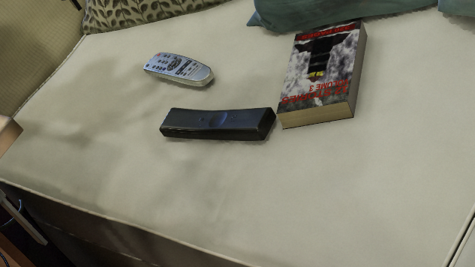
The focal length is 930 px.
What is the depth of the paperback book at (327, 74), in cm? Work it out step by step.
True span ~ 10.9 cm
Opposite edges: (287, 68), (360, 80)
Span in the image = sqrt((360 - 287)**2 + (80 - 68)**2) = 74 px
Distance from the camera = focal length * true span / span in the image = 930 * 10.9 / 74 = 137.0 cm
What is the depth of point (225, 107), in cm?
140.1
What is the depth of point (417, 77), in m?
1.25
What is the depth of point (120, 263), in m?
1.65
